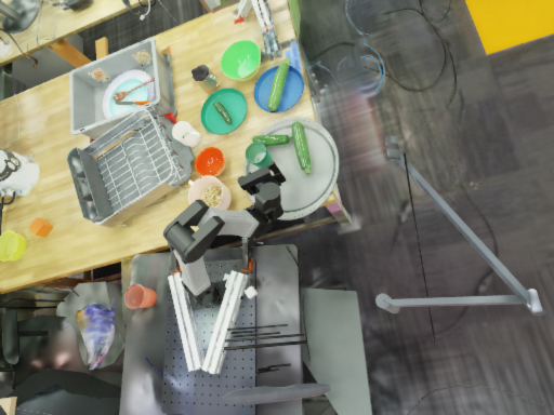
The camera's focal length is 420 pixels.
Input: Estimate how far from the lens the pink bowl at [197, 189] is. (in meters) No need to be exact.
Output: 1.4m
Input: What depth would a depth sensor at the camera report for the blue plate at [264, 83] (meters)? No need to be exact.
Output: 1.5m
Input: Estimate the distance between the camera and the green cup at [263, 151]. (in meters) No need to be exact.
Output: 1.4m
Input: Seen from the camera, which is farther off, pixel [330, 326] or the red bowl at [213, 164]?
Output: the red bowl at [213, 164]
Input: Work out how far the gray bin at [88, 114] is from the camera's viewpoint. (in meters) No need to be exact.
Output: 1.7m
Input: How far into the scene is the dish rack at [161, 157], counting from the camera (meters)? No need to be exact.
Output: 1.5m
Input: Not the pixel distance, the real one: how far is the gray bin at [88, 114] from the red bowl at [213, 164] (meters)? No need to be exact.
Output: 0.6m
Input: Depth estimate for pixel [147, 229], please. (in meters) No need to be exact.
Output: 1.5m
